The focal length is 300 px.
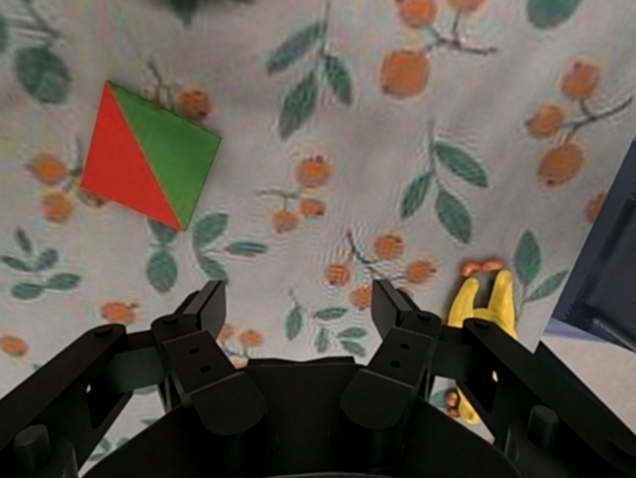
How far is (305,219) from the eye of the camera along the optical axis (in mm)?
211

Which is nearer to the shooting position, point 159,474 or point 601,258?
point 159,474

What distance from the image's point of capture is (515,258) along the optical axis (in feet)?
0.733

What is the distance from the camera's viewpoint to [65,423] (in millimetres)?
74

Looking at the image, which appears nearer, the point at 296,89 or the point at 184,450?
the point at 184,450

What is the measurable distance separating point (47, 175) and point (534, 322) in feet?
1.221

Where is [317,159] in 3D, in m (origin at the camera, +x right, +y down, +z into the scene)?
(0.000, -0.052, 0.195)

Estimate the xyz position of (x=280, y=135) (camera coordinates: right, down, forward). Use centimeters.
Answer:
(-2.4, -6.6, 18.9)

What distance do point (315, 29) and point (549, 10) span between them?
0.131 metres

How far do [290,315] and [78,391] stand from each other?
16.9cm

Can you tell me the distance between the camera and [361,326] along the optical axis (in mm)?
246

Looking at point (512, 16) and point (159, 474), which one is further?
point (512, 16)

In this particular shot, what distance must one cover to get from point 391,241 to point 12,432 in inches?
7.75

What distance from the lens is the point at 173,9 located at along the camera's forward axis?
6.44 inches

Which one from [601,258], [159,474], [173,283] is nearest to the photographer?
[159,474]

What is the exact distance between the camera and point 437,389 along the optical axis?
27.3 cm

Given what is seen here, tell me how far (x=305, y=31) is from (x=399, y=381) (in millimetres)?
181

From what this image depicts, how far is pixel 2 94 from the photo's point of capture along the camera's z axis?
0.180 meters

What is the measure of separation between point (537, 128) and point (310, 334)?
216 millimetres

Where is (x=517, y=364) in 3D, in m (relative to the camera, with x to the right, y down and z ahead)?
(0.056, 0.035, 0.085)

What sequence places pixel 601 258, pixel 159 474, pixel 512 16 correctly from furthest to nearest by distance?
pixel 601 258, pixel 512 16, pixel 159 474

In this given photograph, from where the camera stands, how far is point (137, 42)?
0.170 metres

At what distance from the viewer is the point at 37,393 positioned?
0.235 ft
